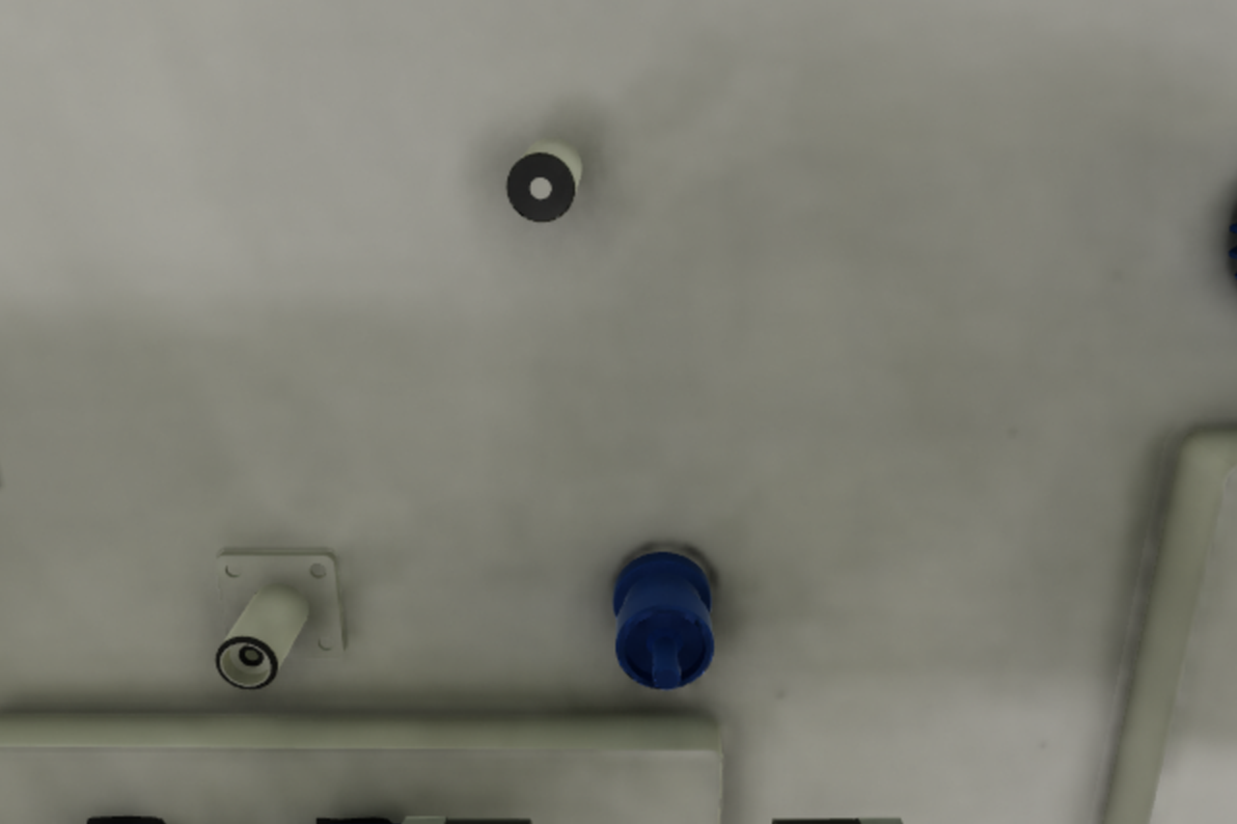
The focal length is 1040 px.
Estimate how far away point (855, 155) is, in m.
0.13
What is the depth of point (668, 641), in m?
0.14
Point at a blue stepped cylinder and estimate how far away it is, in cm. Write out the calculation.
Position in the image: (680, 612)
Endpoints: (615, 623), (709, 619)
Apparent span = sqrt((709 - 615)^2 + (623 - 619)^2) = 94 px
True span: about 1.3 cm
Distance = focal length * true span / apparent span = 1040 * 1.3 / 94 = 14.4 cm
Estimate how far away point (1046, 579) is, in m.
0.15
